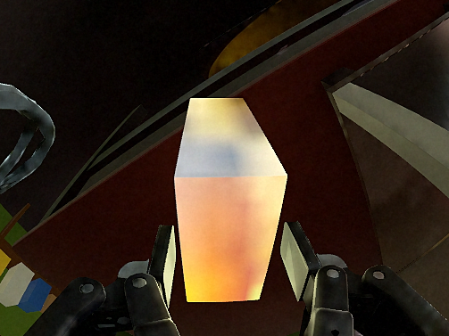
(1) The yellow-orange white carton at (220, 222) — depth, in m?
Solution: 0.100 metres.
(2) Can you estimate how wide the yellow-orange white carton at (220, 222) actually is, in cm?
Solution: 4.2 centimetres.
